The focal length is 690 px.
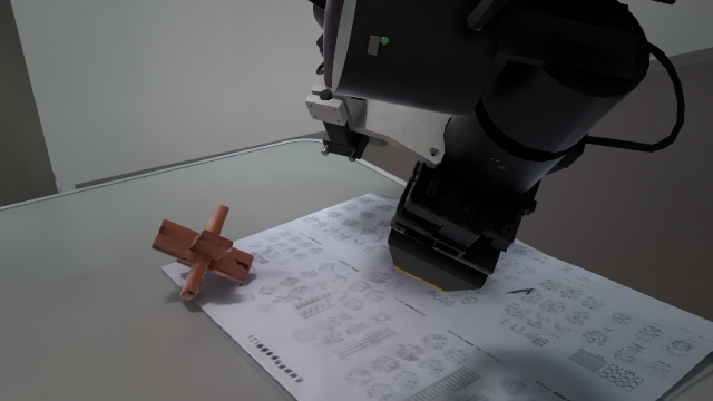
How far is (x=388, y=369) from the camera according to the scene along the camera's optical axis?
0.499 meters

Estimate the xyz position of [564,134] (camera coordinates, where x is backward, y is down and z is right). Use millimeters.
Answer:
(-302, -29, 91)

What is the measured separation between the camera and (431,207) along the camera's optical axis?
36.1 cm

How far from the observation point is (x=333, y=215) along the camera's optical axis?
75.9 centimetres

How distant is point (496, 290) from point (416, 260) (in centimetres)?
21.8

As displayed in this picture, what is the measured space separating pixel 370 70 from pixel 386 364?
28.8cm

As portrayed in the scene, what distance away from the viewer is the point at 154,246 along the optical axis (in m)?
0.598

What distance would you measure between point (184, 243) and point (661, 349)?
0.393 meters

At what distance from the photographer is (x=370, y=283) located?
24.24 inches

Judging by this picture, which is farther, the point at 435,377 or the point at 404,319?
the point at 404,319

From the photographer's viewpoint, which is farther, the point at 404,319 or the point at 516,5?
the point at 404,319

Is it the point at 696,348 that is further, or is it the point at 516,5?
the point at 696,348

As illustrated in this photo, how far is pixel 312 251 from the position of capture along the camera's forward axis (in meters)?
0.683

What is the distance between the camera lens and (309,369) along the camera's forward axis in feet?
1.659

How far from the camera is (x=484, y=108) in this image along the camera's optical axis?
332 millimetres

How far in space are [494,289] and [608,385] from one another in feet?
0.473

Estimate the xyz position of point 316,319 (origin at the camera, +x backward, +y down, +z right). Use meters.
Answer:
(-0.567, 0.097, -0.032)
